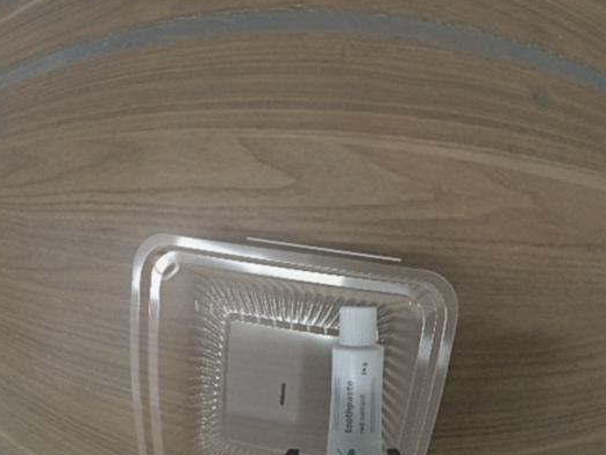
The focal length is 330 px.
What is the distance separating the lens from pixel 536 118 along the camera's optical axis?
151mm

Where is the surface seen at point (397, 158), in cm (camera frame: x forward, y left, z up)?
(16.0, -4.7, 3.5)

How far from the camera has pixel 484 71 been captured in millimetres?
157

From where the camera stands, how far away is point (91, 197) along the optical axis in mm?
181

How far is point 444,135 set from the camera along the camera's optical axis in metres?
0.16

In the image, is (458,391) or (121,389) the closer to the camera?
(458,391)

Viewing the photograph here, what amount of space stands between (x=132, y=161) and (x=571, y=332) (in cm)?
28.3

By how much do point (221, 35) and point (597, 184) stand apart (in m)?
0.25

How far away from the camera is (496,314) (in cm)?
14.8

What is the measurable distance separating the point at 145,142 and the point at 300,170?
0.10m

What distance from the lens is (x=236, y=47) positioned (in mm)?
175

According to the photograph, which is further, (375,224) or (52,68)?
(52,68)

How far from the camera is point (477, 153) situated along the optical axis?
15.4cm

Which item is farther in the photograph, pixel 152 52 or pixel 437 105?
pixel 152 52

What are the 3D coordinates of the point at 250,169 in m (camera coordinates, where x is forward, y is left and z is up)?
(0.168, 0.028, 0.030)

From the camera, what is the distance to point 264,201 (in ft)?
0.55

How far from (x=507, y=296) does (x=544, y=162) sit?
81mm

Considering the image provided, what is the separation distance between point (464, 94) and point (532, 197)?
6.9 centimetres

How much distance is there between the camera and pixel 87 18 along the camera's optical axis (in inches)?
7.77

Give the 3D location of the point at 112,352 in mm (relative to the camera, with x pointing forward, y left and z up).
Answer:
(173, 123, -75)

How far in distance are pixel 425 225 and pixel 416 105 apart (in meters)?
0.07
